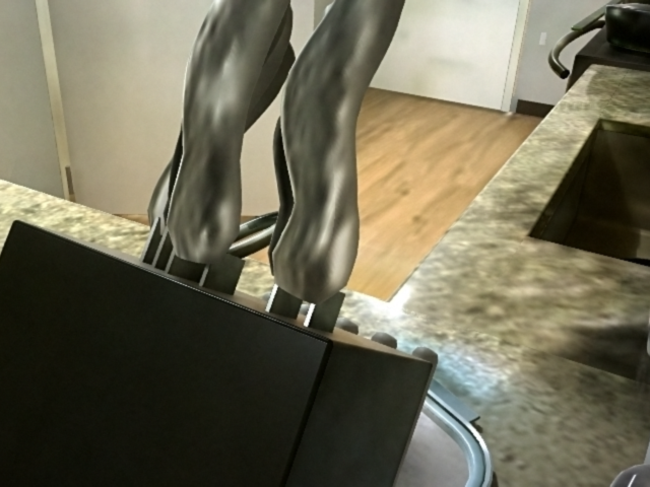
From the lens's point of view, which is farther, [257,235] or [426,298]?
[426,298]

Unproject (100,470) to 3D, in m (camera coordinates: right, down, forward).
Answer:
(-0.066, 0.066, 0.197)

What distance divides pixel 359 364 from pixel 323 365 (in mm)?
26

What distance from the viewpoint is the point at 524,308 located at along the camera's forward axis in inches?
23.26

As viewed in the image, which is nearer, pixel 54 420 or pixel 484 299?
pixel 54 420

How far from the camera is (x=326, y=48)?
186 millimetres

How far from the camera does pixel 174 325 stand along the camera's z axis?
0.198 metres

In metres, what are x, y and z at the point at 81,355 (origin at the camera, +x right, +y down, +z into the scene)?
(-0.075, 0.035, 0.209)

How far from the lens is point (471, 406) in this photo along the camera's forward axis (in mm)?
476

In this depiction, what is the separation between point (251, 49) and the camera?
205 millimetres

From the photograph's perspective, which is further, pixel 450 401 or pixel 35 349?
pixel 450 401

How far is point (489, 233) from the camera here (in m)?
0.717

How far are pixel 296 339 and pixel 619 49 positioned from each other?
62.75 inches

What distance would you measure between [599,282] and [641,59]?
3.348 feet

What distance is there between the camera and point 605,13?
5.026 feet

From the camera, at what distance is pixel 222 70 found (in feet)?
0.667

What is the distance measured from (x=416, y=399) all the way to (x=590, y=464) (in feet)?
0.723

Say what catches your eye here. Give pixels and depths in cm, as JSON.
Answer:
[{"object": "knife", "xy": [222, 77], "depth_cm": 20.4}]
